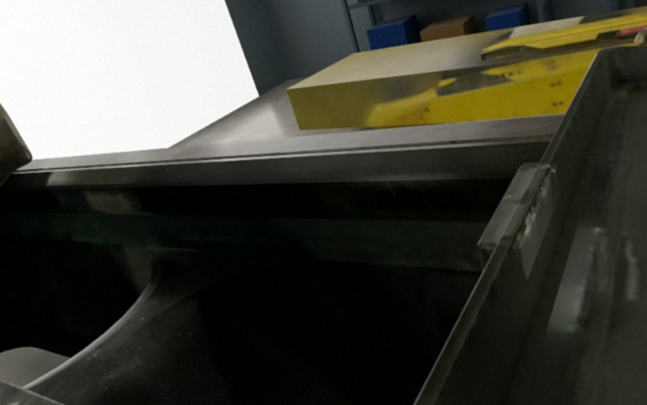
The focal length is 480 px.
From where the camera is, is the point at column 644, row 134 the more distant one compared to the point at column 18, row 149? Return a boolean.
false
Is the point at column 552, row 166 at less than 8.6 cm from the camera? Return a boolean.
false
So how far away from us is the point at column 573, row 338 in this picture, in centimeters?
10
How far does the point at column 51, row 355 lie from the point of view of this shot, in centimeters?
109
Quick one: depth of the point at column 572, row 304, in centimeters?
11
Is the point at column 504, row 241 less than 6 cm out from the lens? Return a boolean.
false
So how far is the point at column 573, row 338 from the point at column 552, row 166, in centimeters?
5
Taking depth into account, what's the distance between the point at column 18, row 149 and the point at column 644, row 134, in centimeters?
56
